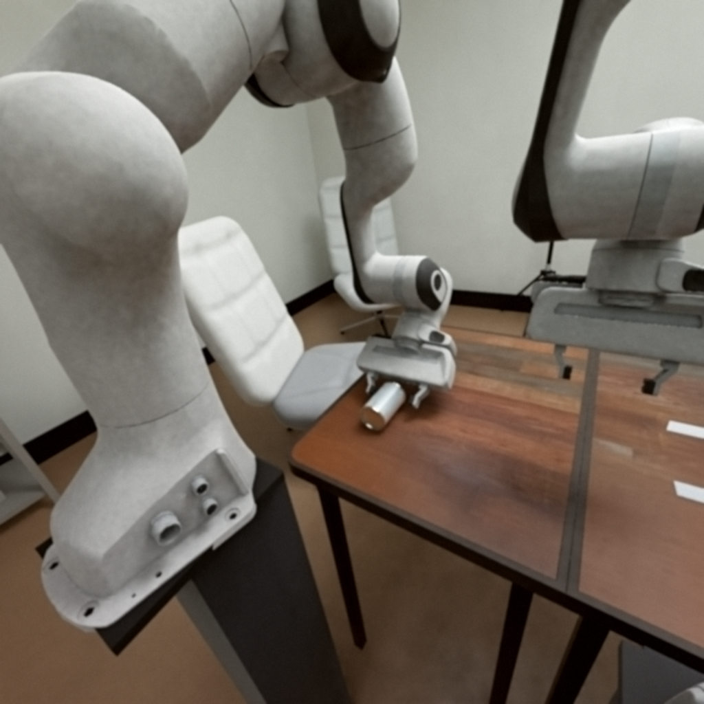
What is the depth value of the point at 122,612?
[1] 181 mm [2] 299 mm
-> [2]
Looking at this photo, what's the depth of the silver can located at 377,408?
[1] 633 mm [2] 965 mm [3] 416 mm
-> [1]
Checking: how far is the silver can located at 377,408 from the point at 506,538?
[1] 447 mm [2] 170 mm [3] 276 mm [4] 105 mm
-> [3]
